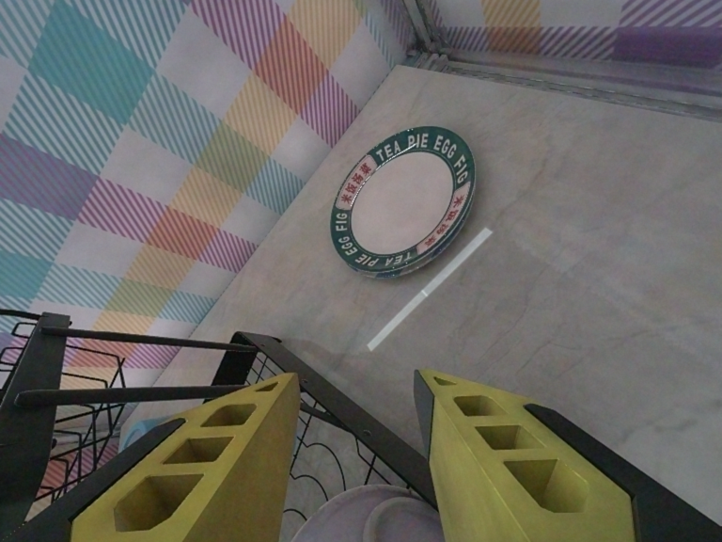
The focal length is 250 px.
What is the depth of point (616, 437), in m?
0.17
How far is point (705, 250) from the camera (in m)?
0.17
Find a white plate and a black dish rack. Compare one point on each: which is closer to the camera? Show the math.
White plate: pixel (407, 190), depth ≈ 32.2 cm
Black dish rack: pixel (29, 454), depth ≈ 10.3 cm
Compare the depths: 10.3 < 32.2
Answer: black dish rack
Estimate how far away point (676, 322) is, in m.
0.17
